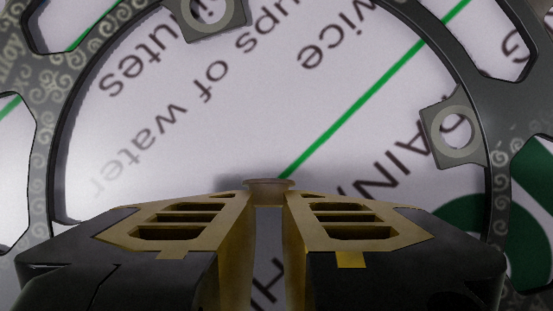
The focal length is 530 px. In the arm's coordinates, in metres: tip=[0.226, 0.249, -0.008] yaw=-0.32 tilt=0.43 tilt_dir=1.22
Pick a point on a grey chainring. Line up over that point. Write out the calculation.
Grey chainring: pixel (492, 136)
Where the gripper would land: (268, 210)
Offset right in the picture: about 0.056 m
Offset up in the picture: about 0.019 m
Picture right, in the arm's axes = (cos(yaw), sin(yaw)) = (cos(-0.32), sin(-0.32)) = (0.949, -0.315)
Picture up, in the arm's axes = (-sin(yaw), cos(yaw)) = (0.315, 0.949)
Move = offset right * picture right + offset up * picture up = 0.056 * (0.949, -0.315) + 0.019 * (0.315, 0.949) = (0.059, 0.000) m
New position = tip + move = (0.226, 0.249) + (0.059, 0.000) = (0.285, 0.249) m
Length of the move = sqrt(0.059^2 + 0.000^2) = 0.059 m
Lined up before moving (within 0.02 m)? 0.059 >= 0.02, so no
